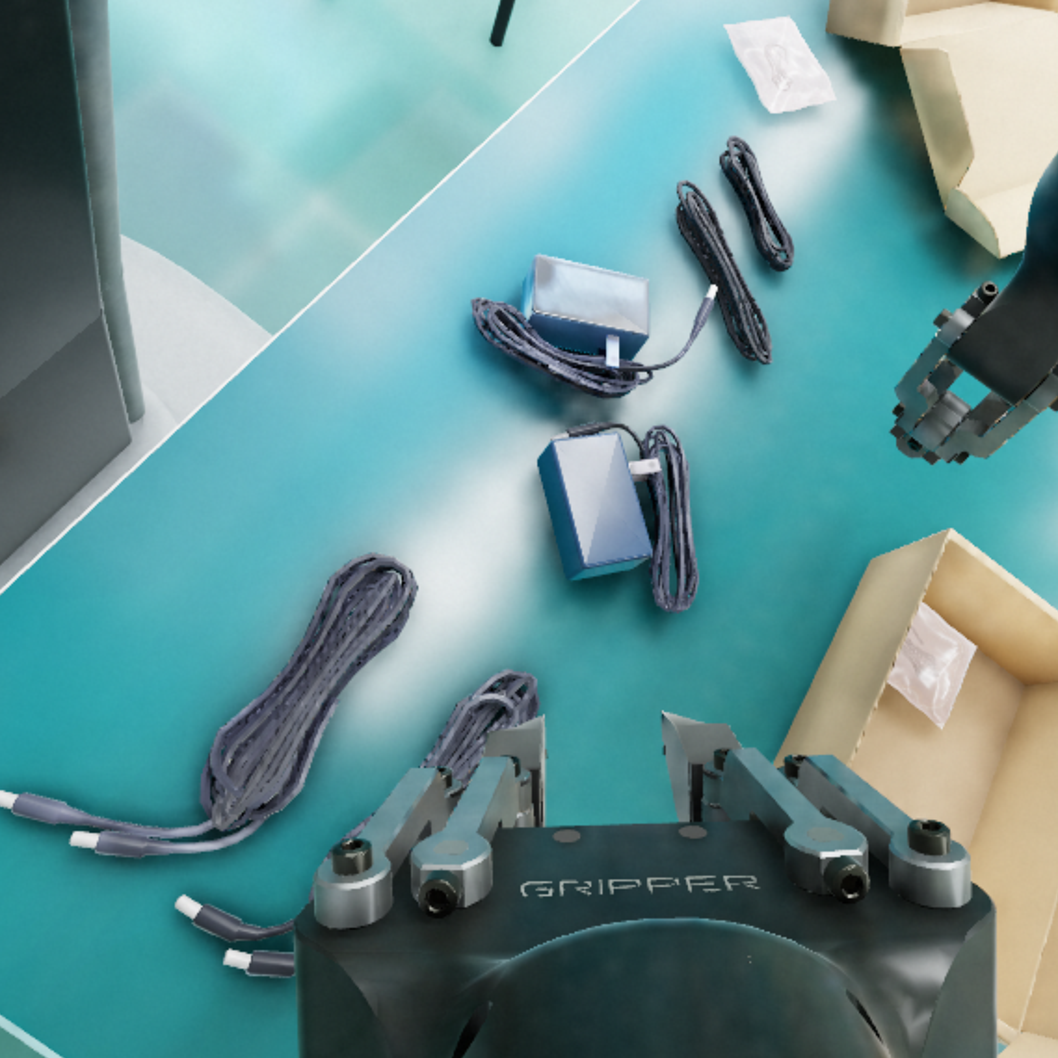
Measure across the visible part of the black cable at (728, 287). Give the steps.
Actual span ~ 10.9 cm
Edges: (678, 180), (764, 364)
Span in pixels = sqrt((764 - 678)**2 + (364 - 180)**2) = 203 px
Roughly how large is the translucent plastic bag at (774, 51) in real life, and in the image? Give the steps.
Actual span ~ 5.9 cm
Edges: (757, 20), (804, 107)
Span in pixels = sqrt((804 - 757)**2 + (107 - 20)**2) = 99 px
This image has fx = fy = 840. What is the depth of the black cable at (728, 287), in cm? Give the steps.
Depth = focal length * actual span / span in pixels = 840 * 10.9 / 203 = 45.1 cm
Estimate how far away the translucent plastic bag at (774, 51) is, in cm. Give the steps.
Depth = focal length * actual span / span in pixels = 840 * 5.9 / 99 = 50.1 cm
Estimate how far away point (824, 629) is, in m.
0.391
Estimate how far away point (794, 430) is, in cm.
42.4
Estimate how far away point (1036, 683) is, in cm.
40.6
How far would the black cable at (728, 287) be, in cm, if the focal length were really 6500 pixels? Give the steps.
Depth = focal length * actual span / span in pixels = 6500 * 10.9 / 203 = 349.0 cm
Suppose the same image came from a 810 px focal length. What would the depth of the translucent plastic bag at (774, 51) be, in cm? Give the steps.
Depth = focal length * actual span / span in pixels = 810 * 5.9 / 99 = 48.3 cm
